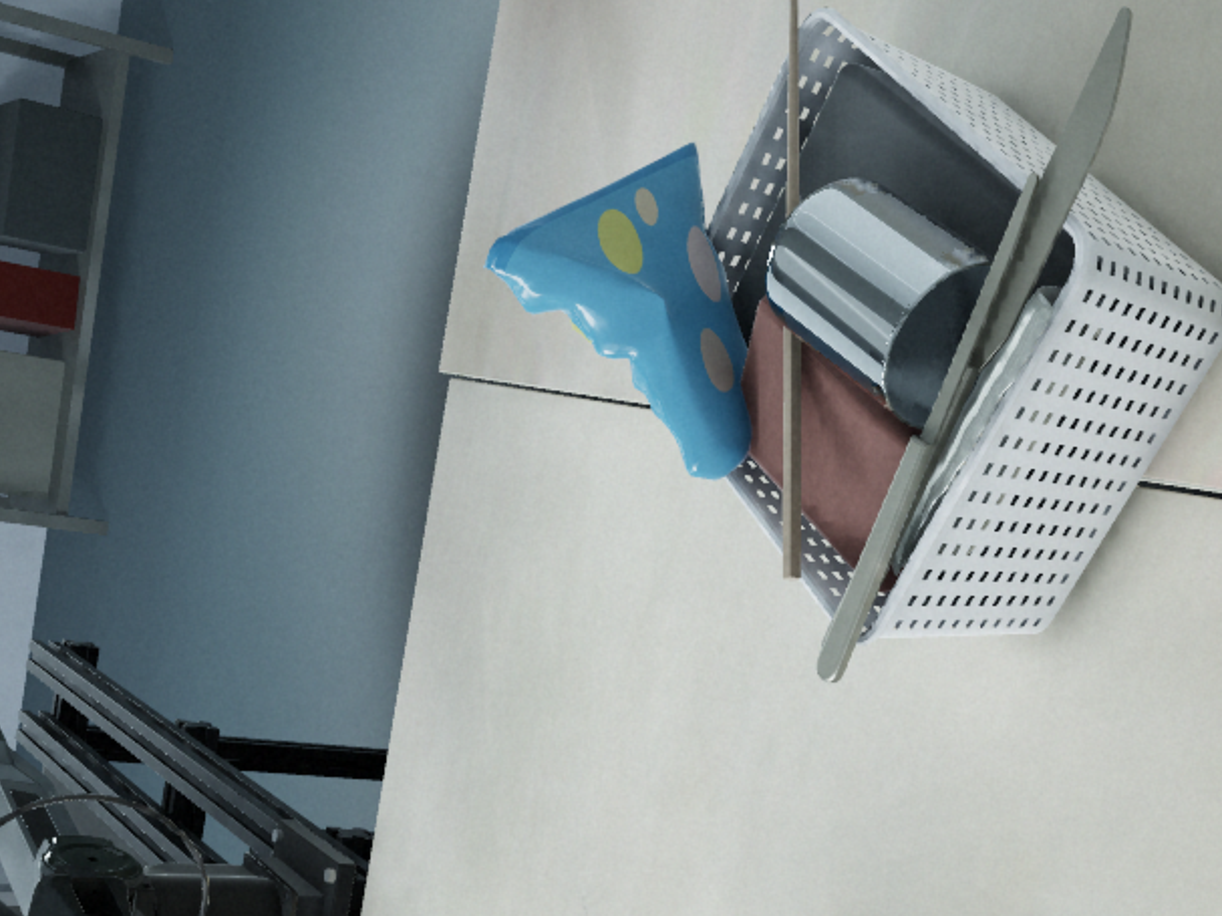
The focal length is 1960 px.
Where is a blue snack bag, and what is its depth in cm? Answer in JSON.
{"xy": [617, 280], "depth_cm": 77.2}
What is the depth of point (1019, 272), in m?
0.660
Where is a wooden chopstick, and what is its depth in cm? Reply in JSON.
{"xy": [792, 419], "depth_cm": 74.1}
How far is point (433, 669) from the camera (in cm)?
121.9
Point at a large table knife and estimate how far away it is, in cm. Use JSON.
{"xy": [1053, 210], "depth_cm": 64.8}
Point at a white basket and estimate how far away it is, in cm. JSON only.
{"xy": [1192, 274], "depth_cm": 71.4}
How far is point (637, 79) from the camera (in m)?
1.057
